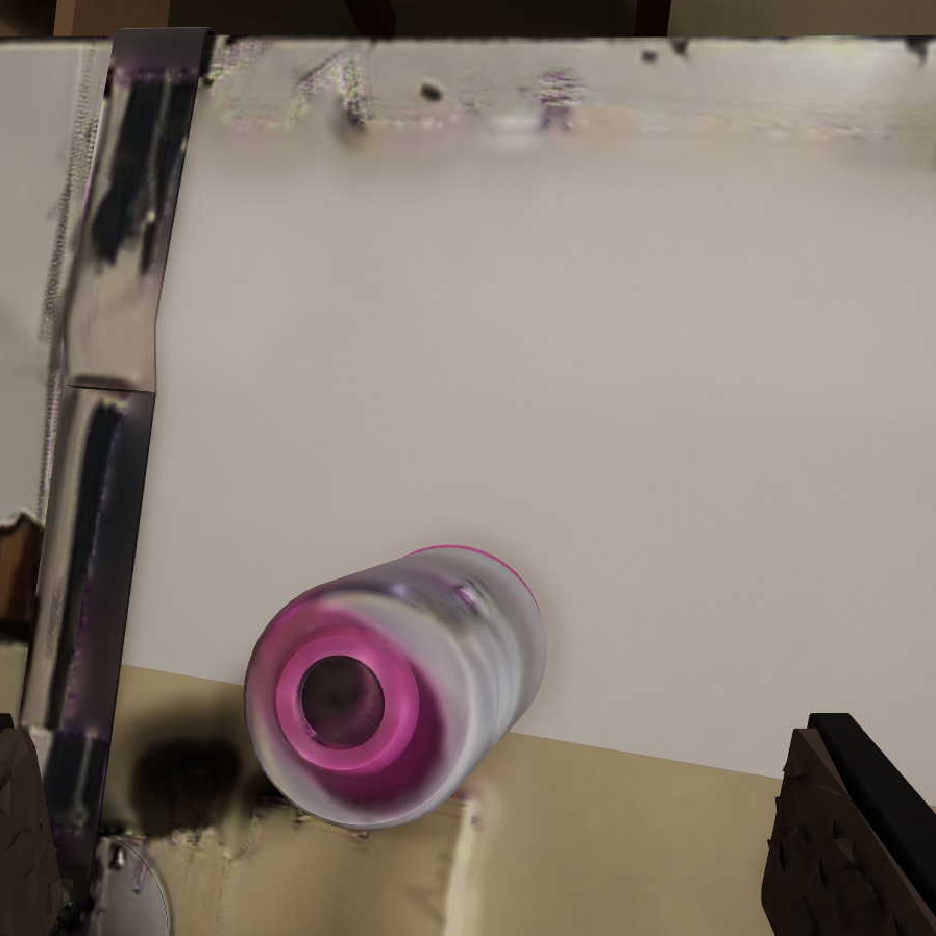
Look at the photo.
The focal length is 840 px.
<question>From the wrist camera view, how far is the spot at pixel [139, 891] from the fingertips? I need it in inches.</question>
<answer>around 9.6 inches</answer>
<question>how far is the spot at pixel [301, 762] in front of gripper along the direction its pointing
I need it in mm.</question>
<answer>around 60 millimetres</answer>
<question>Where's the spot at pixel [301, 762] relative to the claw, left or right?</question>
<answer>left</answer>
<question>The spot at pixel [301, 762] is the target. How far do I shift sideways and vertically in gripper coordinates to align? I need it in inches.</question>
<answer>0.9 inches to the left; 1.6 inches down</answer>
